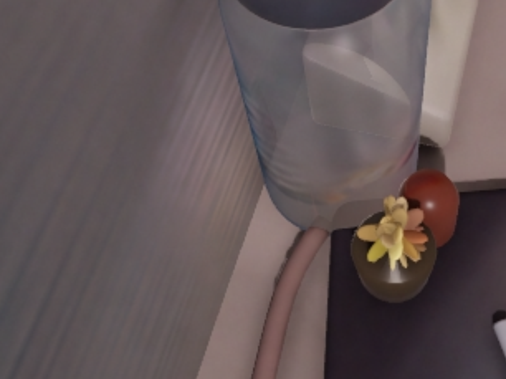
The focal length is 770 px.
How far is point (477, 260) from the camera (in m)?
0.362
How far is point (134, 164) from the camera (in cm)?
25.4
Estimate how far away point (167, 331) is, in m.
0.311
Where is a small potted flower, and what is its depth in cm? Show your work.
Pixel: (404, 262)
Endpoints: (363, 221), (427, 281)
Span in pixels = sqrt((427 - 363)^2 + (281 - 221)^2) = 88 px
True span ≈ 3.8 cm
Depth = focal length * true span / span in pixels = 770 * 3.8 / 88 = 33.2 cm
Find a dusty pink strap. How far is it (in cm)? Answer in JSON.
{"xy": [262, 363], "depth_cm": 34.7}
